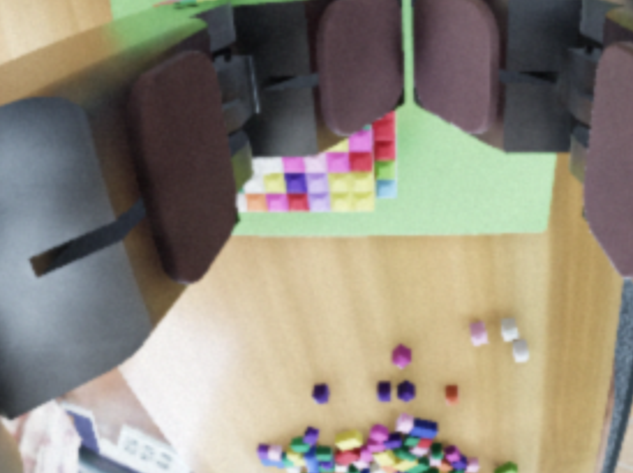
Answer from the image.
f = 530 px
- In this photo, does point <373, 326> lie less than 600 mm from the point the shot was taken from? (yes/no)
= yes
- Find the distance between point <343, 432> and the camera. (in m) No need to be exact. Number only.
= 0.35
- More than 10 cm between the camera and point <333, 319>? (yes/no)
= yes
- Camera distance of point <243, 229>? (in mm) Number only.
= 262
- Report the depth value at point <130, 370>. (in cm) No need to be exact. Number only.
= 35
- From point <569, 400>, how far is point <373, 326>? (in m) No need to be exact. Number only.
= 0.15
